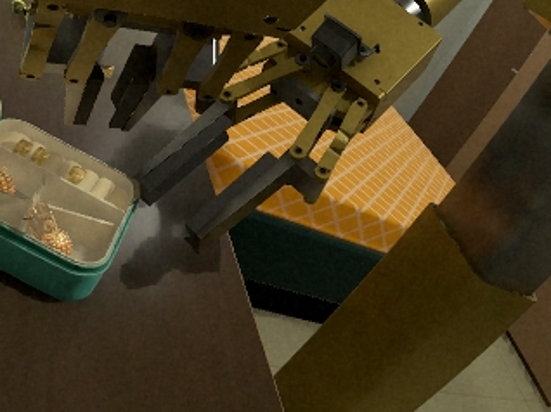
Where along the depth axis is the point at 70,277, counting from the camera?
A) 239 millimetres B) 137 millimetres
A
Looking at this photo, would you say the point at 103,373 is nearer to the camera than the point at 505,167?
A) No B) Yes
B
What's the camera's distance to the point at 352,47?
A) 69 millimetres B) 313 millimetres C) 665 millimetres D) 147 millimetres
B
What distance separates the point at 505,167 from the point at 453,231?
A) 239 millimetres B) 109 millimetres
B
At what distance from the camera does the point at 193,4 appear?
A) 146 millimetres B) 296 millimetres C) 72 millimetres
A
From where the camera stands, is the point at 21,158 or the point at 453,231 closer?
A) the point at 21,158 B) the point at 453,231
A
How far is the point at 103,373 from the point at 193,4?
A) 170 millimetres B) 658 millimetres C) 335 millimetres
A
